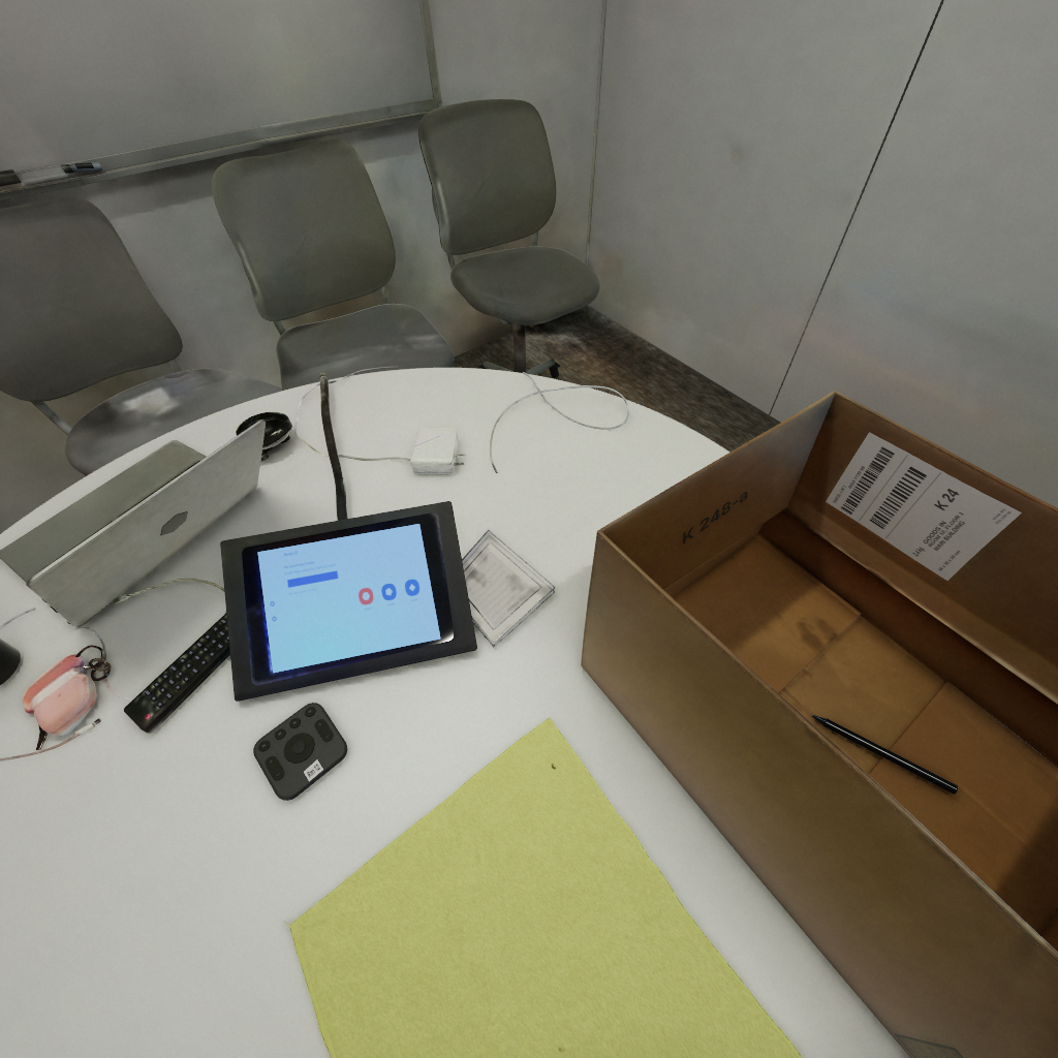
Prompt: closer to camera: the silver laptop at [135, 543] or the chair at [300, 227]?
[A] the silver laptop
[B] the chair
Response: A

Prompt: 0.3 metres: is the dark tablet at [276, 605] wider than that?
[A] No
[B] Yes
Response: A

Prompt: If you measured from the camera, would the dark square remote at [309, 756] or the clear flat square at [515, 597] be closer?
[A] the dark square remote
[B] the clear flat square
Response: A

